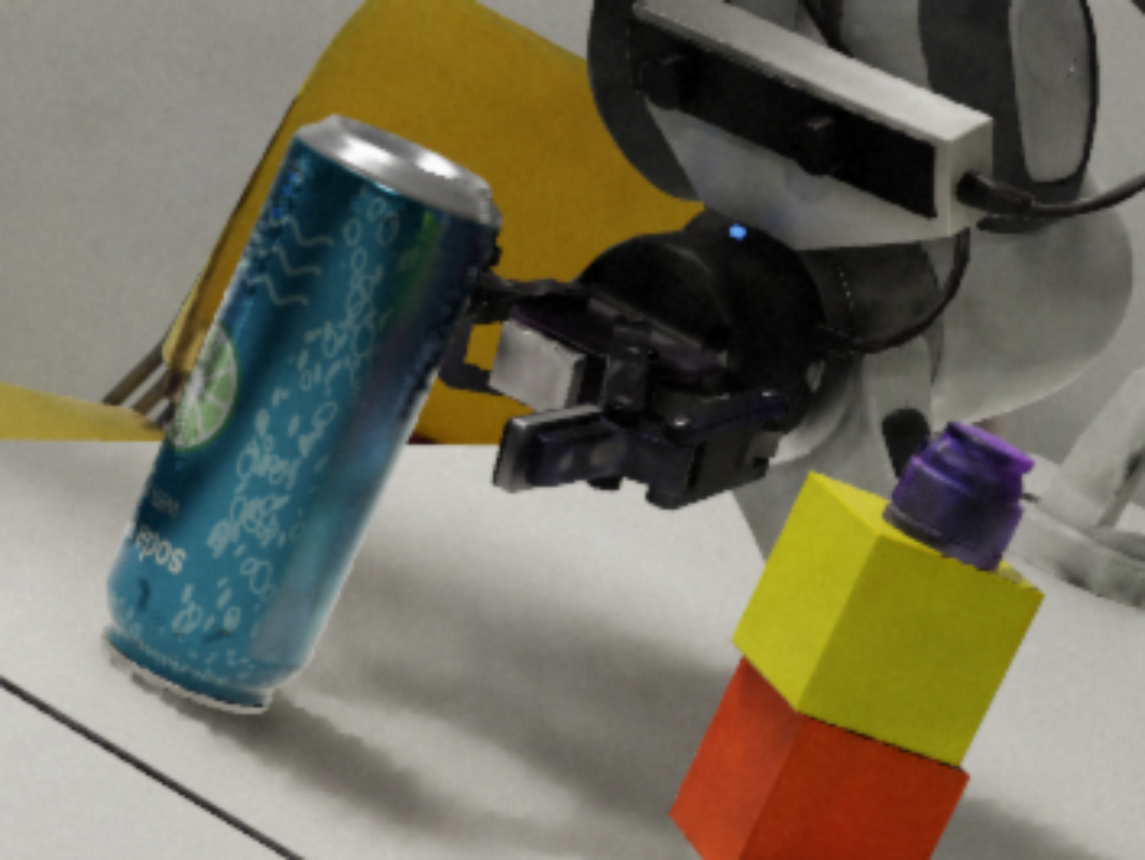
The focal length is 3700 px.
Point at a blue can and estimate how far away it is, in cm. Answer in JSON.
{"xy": [303, 332], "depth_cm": 103.6}
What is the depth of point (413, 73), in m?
2.447
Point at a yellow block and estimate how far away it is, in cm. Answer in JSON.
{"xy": [844, 624], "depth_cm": 90.5}
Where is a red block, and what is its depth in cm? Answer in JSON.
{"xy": [802, 809], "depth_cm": 92.4}
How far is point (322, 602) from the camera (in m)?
1.073
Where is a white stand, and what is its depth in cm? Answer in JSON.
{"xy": [1104, 556], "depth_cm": 195.8}
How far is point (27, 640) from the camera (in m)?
1.061
